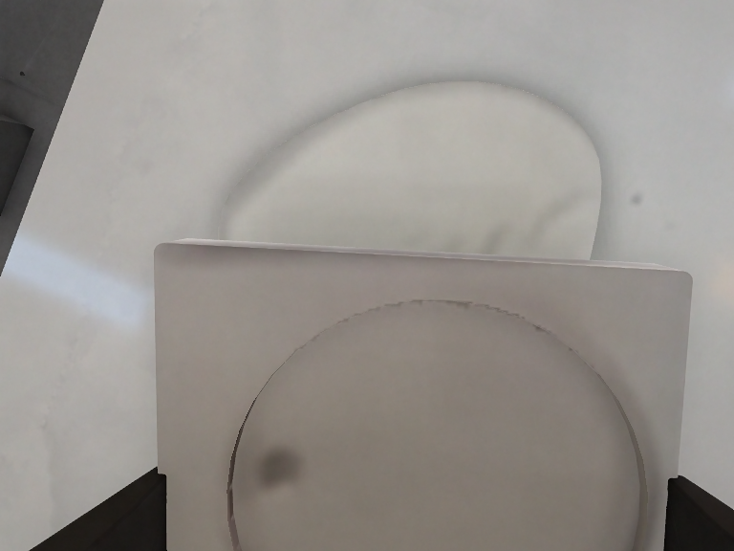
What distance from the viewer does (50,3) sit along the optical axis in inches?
26.08

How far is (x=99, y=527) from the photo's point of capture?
89mm

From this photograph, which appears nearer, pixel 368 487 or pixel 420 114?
pixel 368 487

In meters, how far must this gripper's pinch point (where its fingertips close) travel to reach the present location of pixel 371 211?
0.064

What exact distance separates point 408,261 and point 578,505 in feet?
0.151

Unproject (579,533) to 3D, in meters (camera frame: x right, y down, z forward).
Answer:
(0.033, 0.040, 0.109)

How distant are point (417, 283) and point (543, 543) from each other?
0.149 ft

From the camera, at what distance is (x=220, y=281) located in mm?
104

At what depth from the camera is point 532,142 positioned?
0.149 meters

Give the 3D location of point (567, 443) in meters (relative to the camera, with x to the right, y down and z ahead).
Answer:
(0.030, 0.025, 0.108)

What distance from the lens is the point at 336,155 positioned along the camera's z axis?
15.2 centimetres

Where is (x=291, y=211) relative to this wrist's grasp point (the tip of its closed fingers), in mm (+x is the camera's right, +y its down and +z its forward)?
(-24, -50, 40)

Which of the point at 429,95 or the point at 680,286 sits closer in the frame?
the point at 680,286

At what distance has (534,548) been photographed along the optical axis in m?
0.110

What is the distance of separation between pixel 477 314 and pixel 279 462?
38 millimetres

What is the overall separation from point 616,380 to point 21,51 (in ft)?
2.323

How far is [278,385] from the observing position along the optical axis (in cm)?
10.9

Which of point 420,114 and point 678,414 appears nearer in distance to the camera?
point 678,414

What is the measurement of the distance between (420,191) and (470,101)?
21 mm

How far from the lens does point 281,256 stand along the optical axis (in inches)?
4.07

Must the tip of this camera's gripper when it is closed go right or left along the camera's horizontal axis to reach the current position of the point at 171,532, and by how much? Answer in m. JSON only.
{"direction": "left", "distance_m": 0.037}

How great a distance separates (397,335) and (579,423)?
31 millimetres

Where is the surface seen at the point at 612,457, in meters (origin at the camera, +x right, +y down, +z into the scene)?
(0.037, 0.028, 0.108)

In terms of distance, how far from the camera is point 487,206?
0.151 m
